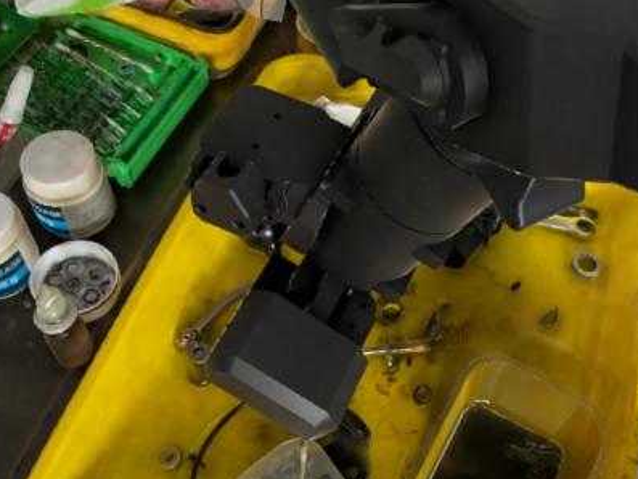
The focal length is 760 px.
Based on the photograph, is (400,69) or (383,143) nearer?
(400,69)

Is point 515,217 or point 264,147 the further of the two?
point 264,147

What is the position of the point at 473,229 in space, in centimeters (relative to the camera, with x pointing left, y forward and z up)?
(-9.6, 46.8, 0.7)

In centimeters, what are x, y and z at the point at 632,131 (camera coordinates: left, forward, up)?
(-7.4, 17.6, 2.6)

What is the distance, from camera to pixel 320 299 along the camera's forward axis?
1.117 feet

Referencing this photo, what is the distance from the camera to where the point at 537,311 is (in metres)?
0.47

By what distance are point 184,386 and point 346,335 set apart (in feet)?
0.44

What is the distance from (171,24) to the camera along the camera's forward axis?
1.737ft

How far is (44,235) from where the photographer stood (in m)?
0.49

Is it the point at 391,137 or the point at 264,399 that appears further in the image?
the point at 264,399

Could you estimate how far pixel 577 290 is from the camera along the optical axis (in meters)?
0.48

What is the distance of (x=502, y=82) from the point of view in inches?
7.66

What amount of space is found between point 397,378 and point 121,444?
15.7 cm

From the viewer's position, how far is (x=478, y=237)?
470 millimetres

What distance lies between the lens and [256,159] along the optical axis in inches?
12.89

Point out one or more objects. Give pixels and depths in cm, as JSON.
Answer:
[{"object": "clear plastic box", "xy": [471, 474], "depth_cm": 40.9}]

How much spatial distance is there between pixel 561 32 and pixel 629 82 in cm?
1.9

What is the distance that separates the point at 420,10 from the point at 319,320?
162 millimetres
